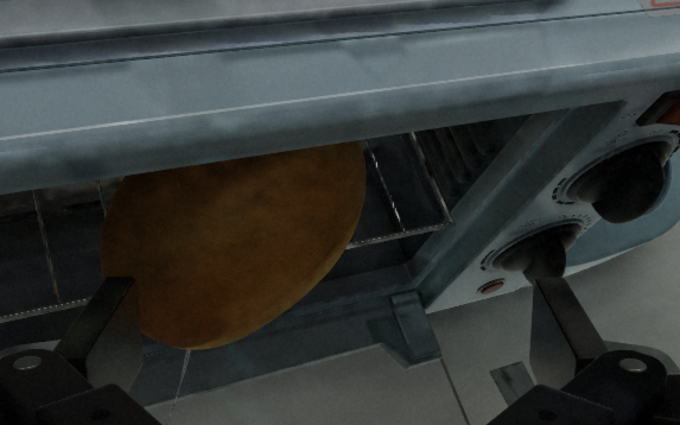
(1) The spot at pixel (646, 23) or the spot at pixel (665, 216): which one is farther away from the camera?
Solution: Measured from the camera, the farther of the spot at pixel (646, 23) and the spot at pixel (665, 216) is the spot at pixel (665, 216).
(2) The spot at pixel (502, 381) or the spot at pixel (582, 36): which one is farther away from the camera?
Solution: Measured from the camera, the farther of the spot at pixel (502, 381) and the spot at pixel (582, 36) is the spot at pixel (502, 381).
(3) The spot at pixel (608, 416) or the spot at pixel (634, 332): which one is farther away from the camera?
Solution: Measured from the camera, the farther of the spot at pixel (608, 416) and the spot at pixel (634, 332) is the spot at pixel (634, 332).
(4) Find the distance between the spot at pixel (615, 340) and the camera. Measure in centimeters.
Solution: The spot at pixel (615, 340) lies at roughly 41.4 cm from the camera.
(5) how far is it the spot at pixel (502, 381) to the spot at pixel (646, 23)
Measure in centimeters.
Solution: Going straight from the spot at pixel (502, 381) to the spot at pixel (646, 23) covers 21.0 cm.
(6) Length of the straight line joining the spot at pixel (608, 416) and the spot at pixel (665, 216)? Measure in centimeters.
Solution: The direct distance between the spot at pixel (608, 416) and the spot at pixel (665, 216) works out to 31.6 cm.
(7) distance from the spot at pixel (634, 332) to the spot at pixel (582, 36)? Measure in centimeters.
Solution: The estimated distance from the spot at pixel (582, 36) to the spot at pixel (634, 332) is 25.0 cm.
